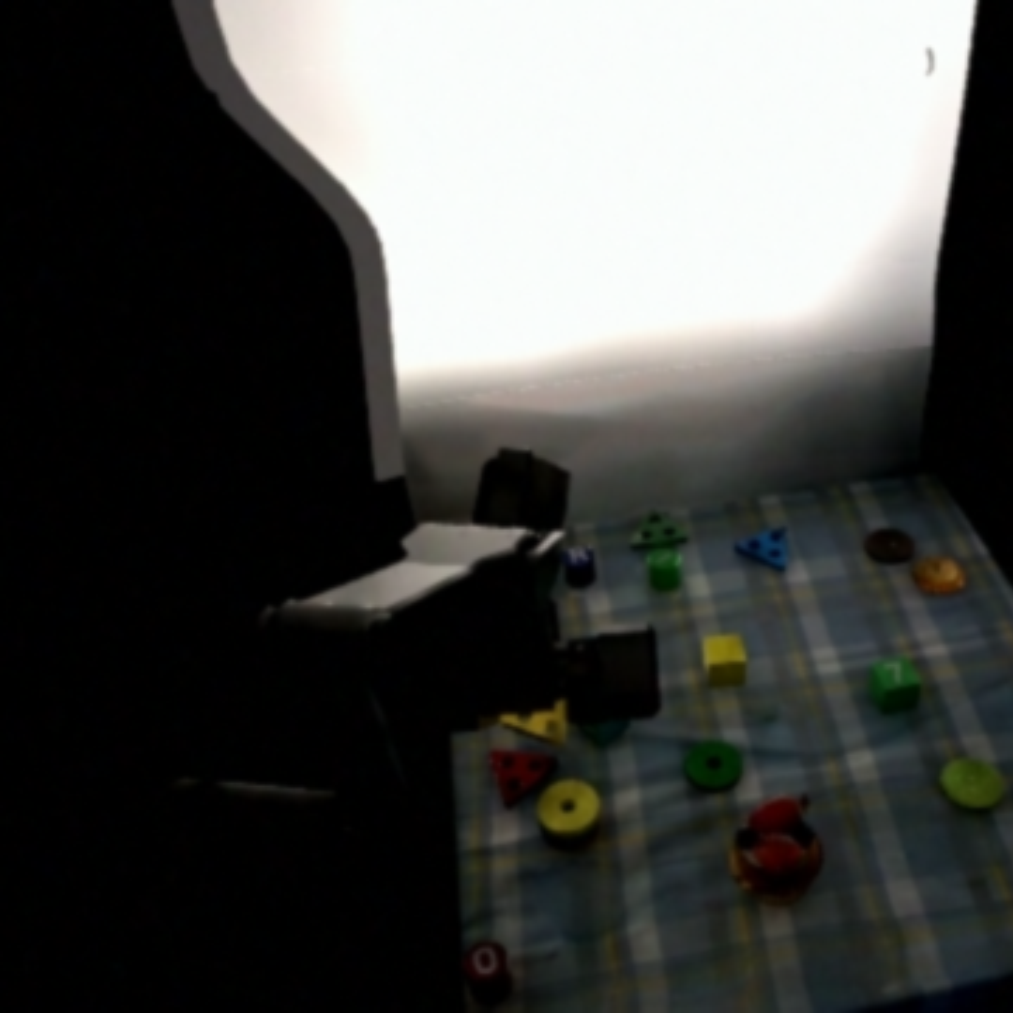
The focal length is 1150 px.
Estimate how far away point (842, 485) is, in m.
1.130
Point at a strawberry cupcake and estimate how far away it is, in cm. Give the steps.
Location: (794, 856)
Edge pixels: (729, 867), (821, 839)
Size in pixels = √((821 - 729)² + (867 - 839)²) = 96 px
Actual size ≈ 6.7 cm
Distance from the camera = focal length × actual size / size in pixels = 1150 × 6.7 / 96 = 80.3 cm
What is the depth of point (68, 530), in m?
1.029
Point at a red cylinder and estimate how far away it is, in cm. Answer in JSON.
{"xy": [482, 963], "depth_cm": 72.4}
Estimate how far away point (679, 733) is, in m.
0.898
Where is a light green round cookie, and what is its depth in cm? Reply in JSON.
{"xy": [986, 783], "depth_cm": 84.4}
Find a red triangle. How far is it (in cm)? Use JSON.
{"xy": [524, 789], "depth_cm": 85.5}
